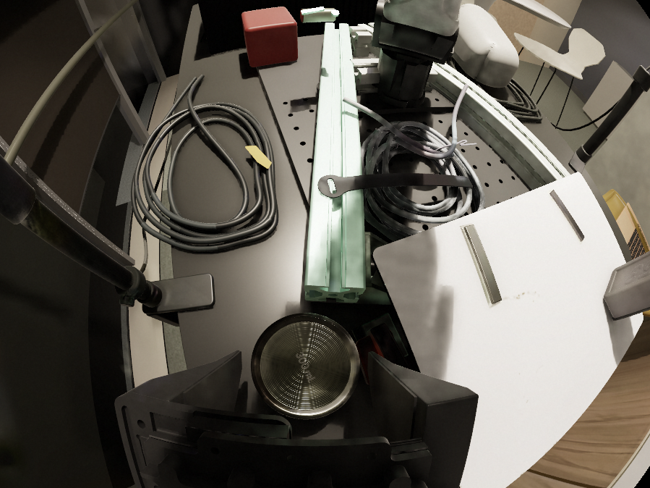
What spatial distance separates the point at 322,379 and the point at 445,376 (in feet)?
0.25

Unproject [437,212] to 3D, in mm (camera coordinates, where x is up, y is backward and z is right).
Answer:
(27, -231, 100)

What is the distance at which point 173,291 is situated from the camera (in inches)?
8.18

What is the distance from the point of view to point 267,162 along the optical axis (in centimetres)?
25.6

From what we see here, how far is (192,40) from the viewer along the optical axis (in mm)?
424

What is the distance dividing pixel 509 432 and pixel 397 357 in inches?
4.00

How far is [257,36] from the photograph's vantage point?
0.969 ft

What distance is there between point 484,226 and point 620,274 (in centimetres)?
18.1

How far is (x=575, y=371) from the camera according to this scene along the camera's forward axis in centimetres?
14.3

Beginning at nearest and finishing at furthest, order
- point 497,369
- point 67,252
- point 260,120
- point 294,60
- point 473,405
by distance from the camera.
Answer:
point 473,405 < point 67,252 < point 497,369 < point 260,120 < point 294,60

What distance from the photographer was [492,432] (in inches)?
5.06

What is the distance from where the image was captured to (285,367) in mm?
133

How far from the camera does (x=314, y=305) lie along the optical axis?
21.6 cm

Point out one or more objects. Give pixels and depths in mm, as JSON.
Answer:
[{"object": "grey block", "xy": [616, 295], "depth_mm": 150}, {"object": "white board", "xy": [533, 376], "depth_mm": 143}, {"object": "red box", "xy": [272, 38], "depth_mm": 305}, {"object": "short round cylinder", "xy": [301, 373], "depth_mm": 132}, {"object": "grey cable coil", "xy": [377, 153], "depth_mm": 238}, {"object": "white case", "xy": [485, 40], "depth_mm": 299}]

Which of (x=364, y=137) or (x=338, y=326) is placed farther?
(x=364, y=137)

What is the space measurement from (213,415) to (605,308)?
0.32m

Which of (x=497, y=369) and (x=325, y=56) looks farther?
(x=325, y=56)

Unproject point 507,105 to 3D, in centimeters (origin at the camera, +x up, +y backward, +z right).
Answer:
(22.2, -34.4, 29.7)
